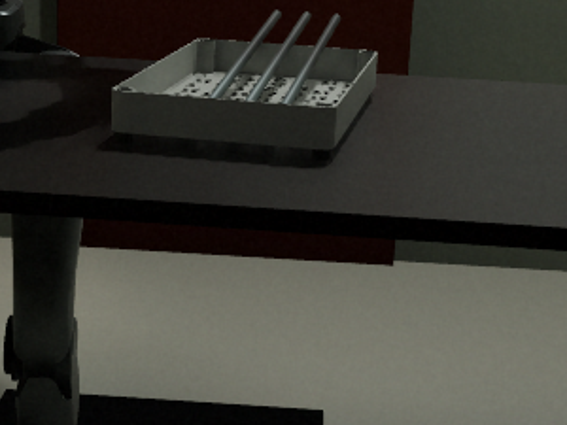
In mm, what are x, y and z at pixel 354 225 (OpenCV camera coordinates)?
(48, 9, 930)

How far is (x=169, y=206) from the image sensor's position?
0.936 m

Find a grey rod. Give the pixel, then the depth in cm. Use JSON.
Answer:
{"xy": [290, 95], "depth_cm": 116.7}

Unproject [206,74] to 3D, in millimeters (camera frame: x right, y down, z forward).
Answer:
(-75, -135, 1356)

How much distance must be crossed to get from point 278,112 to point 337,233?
0.165m

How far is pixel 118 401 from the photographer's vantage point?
236.4 centimetres

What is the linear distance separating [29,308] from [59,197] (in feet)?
2.233

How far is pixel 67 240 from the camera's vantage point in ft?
5.185

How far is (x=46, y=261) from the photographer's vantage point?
1.579 meters

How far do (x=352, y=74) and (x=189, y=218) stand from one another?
1.496ft

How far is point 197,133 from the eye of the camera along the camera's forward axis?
3.543 ft

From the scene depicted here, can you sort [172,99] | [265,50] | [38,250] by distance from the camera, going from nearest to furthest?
1. [172,99]
2. [265,50]
3. [38,250]

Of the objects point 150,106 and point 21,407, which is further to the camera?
point 21,407

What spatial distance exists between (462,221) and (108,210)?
23.8cm

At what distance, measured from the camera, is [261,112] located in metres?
1.067

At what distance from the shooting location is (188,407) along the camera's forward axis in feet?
7.732

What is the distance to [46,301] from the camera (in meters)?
1.592
